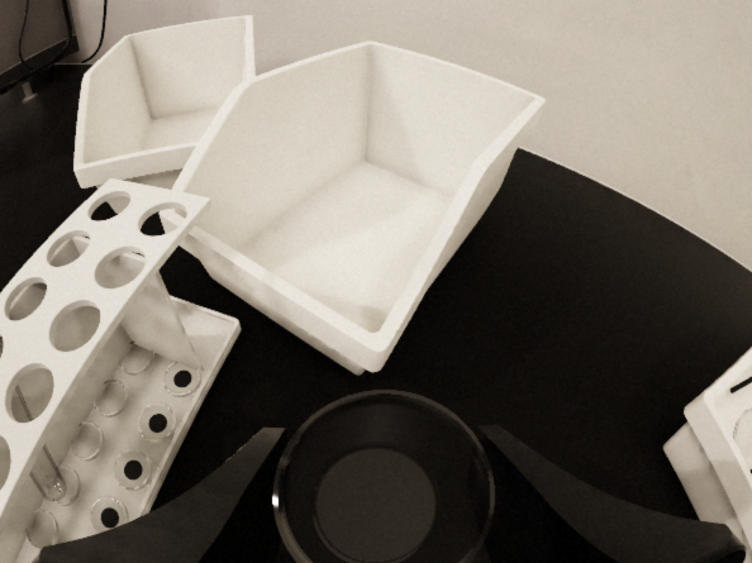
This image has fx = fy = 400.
How far past the fingertips, in the pointing direction, is the white bin seen at column 322, row 166 in cm? Answer in JSON. -> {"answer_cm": 24.1}
wrist view, how much up or down to line the jaws with the white bin seen at column 322, row 166 in cm? Answer in JSON. Use signs: + is down. -> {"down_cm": -9.8}
How far does the white bin seen at column 322, row 166 sit to either side of the jaws in cm? Answer in JSON. Positive means left. -> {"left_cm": 3.6}
